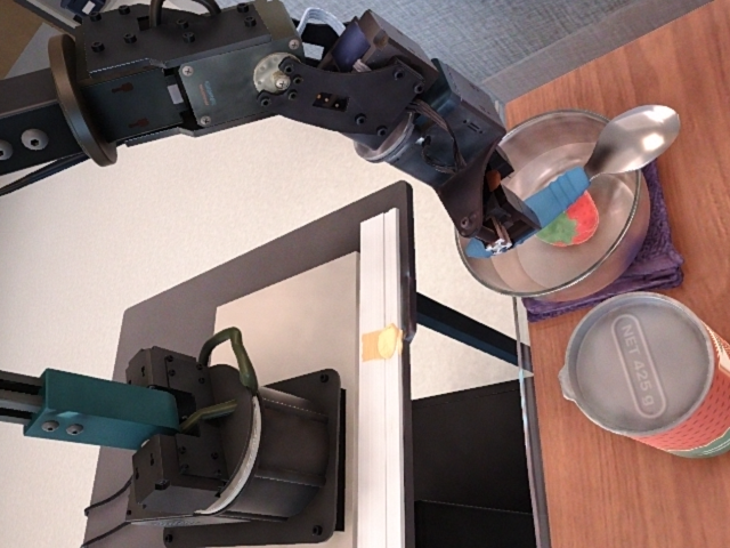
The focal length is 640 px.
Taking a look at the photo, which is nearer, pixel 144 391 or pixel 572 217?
pixel 572 217

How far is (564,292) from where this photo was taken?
14.04 inches

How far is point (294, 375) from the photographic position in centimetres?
55.8

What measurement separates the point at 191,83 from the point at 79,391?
0.215 metres

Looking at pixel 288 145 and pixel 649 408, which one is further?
pixel 288 145

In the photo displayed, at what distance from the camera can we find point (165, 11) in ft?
0.823

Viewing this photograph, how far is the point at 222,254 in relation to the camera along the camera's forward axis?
82.90 inches

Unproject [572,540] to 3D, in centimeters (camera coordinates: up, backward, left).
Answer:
(-15.0, -35.8, -11.7)

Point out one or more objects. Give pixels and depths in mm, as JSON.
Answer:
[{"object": "tomato sauce can", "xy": [662, 352], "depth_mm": 286}, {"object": "spoon", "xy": [654, 137], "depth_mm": 328}]

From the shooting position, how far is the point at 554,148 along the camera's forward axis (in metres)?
0.413

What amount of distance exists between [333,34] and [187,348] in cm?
50.6

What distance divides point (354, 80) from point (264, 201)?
182.2 centimetres

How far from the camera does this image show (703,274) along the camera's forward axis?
14.03 inches

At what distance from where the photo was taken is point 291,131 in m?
2.060

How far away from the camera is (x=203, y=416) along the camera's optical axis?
1.369 ft

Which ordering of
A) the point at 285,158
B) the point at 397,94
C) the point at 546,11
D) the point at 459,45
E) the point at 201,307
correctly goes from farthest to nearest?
the point at 285,158, the point at 201,307, the point at 459,45, the point at 546,11, the point at 397,94

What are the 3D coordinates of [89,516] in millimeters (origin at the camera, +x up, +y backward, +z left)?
(-282, -738, 320)

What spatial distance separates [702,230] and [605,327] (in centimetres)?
10.9
